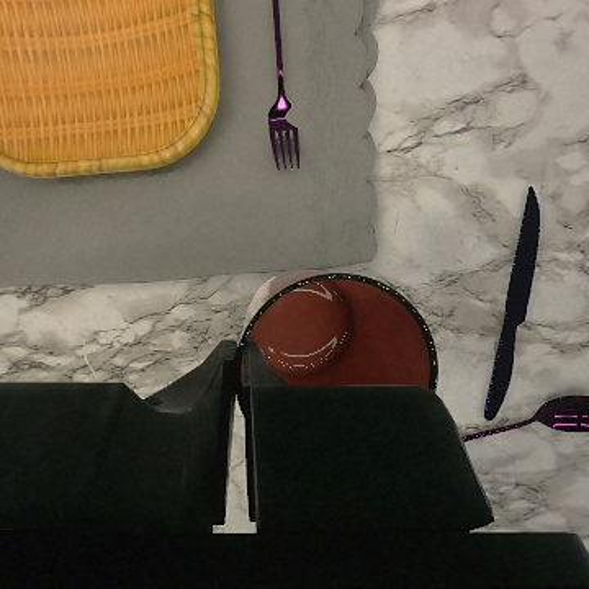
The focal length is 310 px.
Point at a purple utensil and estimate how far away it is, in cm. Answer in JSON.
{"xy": [573, 408], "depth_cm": 29.6}
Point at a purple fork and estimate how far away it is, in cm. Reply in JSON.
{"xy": [275, 125], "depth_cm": 25.3}
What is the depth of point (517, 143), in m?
0.26
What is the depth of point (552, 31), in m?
0.25
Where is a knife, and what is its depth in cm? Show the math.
Position in the image: (517, 311)
Endpoints: (493, 418), (537, 197)
Size in the image = sqrt((537 - 493)^2 + (418 - 197)^2) = 225 px
Physical size ≈ 20.6 cm
Depth = focal length * physical size / size in the image = 310 * 20.6 / 225 = 28.4 cm
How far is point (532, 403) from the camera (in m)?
0.30
